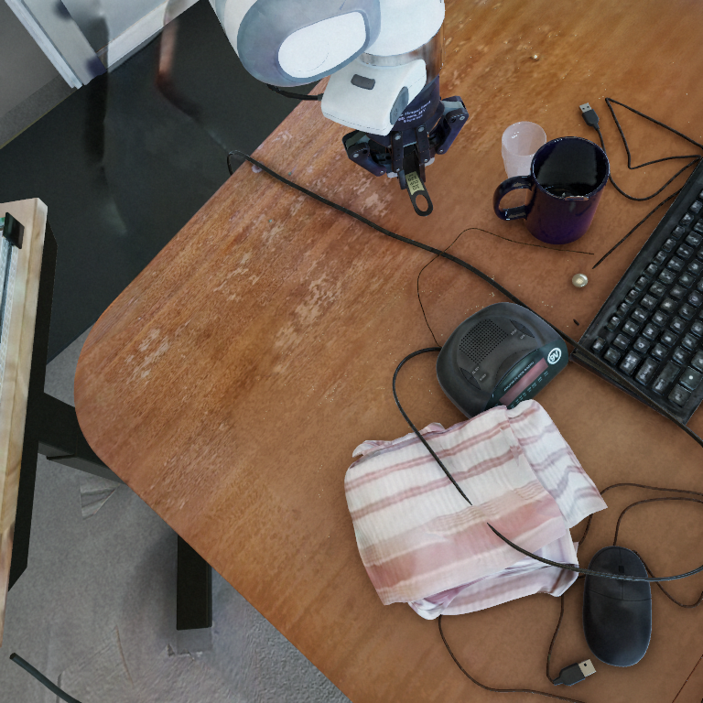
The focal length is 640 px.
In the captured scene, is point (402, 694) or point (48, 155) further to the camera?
point (48, 155)

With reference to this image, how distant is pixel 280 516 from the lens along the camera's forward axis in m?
0.711

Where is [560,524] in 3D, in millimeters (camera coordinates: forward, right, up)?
(594, 193, -160)

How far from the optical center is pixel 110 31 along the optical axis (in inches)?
79.47

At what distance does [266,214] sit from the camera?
851 mm

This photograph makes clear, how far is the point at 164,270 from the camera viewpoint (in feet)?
2.775

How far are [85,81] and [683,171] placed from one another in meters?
1.907

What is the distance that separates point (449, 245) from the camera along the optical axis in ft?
2.600

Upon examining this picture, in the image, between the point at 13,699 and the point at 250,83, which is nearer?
the point at 13,699

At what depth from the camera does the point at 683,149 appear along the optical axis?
0.788 meters

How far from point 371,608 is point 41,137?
1921 millimetres

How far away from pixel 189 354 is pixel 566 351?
446 mm

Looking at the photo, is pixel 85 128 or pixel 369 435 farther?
pixel 85 128

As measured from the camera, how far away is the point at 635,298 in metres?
0.706

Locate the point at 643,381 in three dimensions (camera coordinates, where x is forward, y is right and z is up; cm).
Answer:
(67.8, 30.8, -3.1)

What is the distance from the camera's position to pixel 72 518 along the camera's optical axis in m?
1.583

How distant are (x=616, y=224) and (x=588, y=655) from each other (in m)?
0.477

